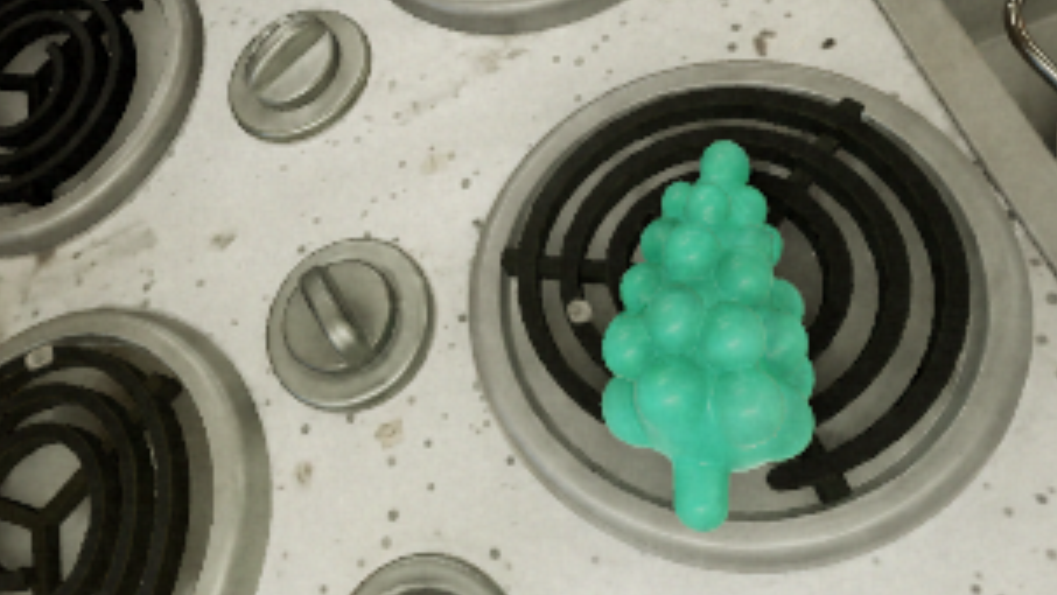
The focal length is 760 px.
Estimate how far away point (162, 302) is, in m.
0.25
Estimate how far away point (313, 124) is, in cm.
25.2
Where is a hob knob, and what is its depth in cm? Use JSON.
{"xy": [358, 330], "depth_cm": 20.7}
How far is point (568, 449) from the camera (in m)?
0.18
